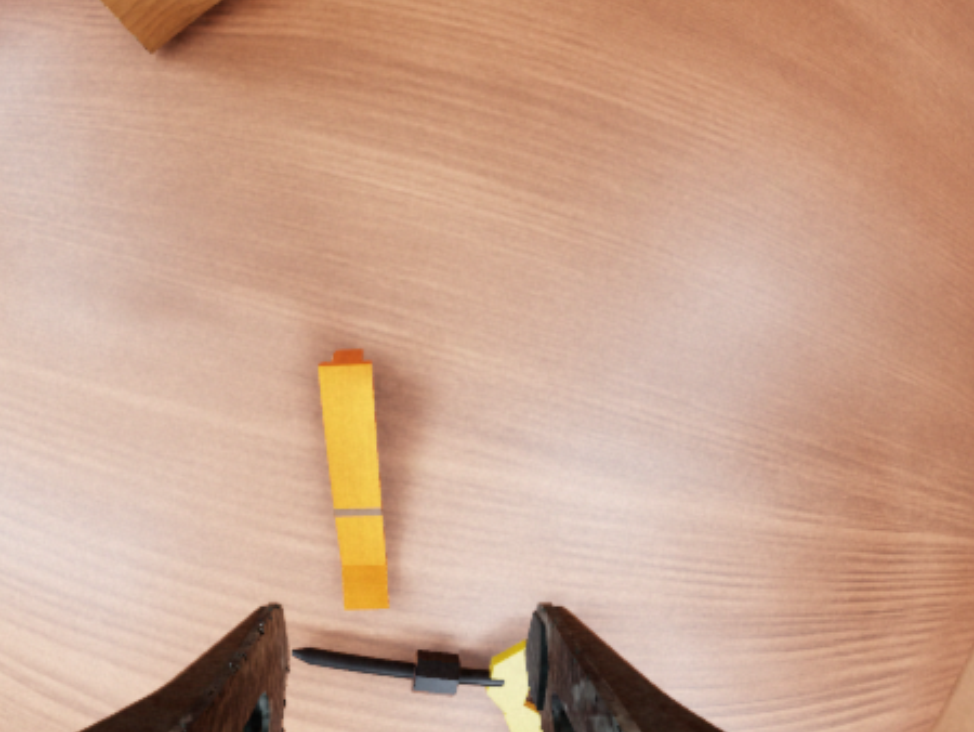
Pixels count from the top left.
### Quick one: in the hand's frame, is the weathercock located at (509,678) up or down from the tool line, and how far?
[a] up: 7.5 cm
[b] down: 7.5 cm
[b]

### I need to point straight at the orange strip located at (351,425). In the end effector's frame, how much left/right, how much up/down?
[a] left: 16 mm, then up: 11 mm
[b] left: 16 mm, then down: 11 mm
[a]

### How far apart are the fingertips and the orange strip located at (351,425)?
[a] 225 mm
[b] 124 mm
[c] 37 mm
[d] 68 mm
[d]

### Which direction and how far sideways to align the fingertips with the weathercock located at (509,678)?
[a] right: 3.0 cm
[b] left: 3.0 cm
[a]

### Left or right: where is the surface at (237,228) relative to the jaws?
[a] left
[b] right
[a]

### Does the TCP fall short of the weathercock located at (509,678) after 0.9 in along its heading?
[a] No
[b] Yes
[b]

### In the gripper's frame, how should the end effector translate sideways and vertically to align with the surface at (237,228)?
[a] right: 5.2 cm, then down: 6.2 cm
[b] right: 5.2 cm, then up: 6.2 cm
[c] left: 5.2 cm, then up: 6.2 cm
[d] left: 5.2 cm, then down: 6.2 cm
[c]

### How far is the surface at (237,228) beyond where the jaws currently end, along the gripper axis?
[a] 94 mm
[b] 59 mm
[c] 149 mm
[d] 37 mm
[a]

